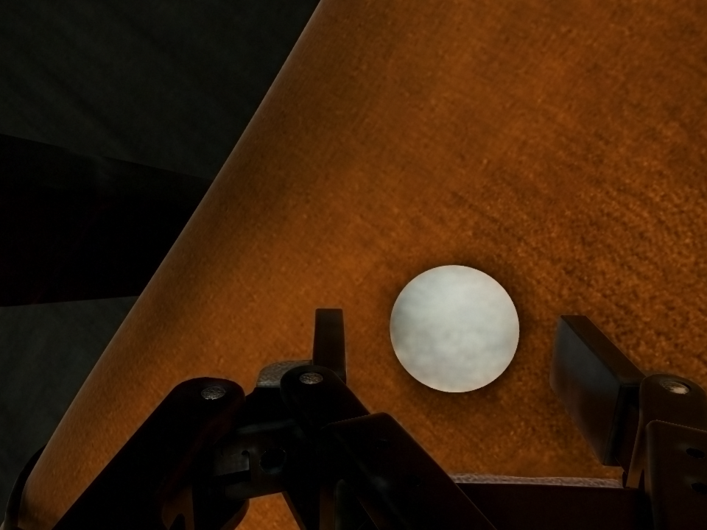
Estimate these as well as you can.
Estimate the camera's range to the spot at pixel (127, 10). (Unit: cm) Answer in a sentence. I'd say 78.9 cm.
Estimate the camera's range to the small white ball at (463, 308). (Unit: cm) Answer in a sentence. I'd say 16.4 cm.
Estimate the camera's range to the spot at pixel (353, 464). (Unit: cm) Answer in a sentence. I'd say 8.8 cm.
Estimate the camera's range to the spot at pixel (192, 388). (Unit: cm) Answer in a sentence. I'd say 11.3 cm.
